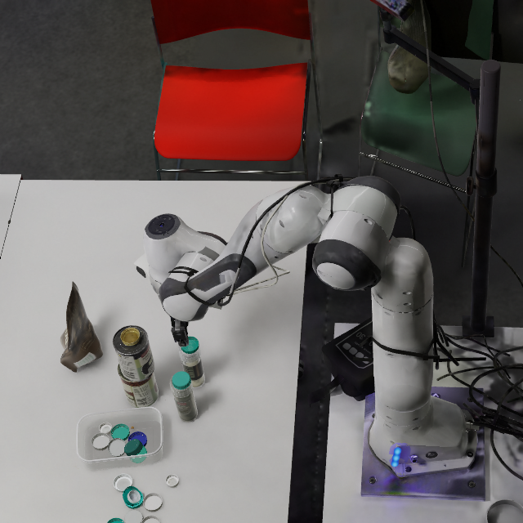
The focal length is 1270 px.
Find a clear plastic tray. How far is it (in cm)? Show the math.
Position in the image: (149, 417)
Edges: (76, 443), (162, 433)
Span in the image = √((162 − 76)² + (443 − 433)²) = 87 px
True span ≈ 18.7 cm
Depth = focal length × true span / span in the image = 1270 × 18.7 / 87 = 273.0 cm
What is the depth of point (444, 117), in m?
3.660
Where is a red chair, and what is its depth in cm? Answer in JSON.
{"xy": [249, 96], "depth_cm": 381.9}
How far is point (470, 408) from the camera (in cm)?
267.8
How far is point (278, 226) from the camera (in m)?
2.194
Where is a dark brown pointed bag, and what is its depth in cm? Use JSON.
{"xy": [78, 322], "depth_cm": 279.5}
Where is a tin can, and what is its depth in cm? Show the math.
Position in the image: (137, 399)
Edges: (123, 388), (155, 377)
Span in the image = √((155 − 123)² + (388 − 377)²) = 34 px
True span ≈ 7.2 cm
Depth = focal length × true span / span in the image = 1270 × 7.2 / 34 = 268.9 cm
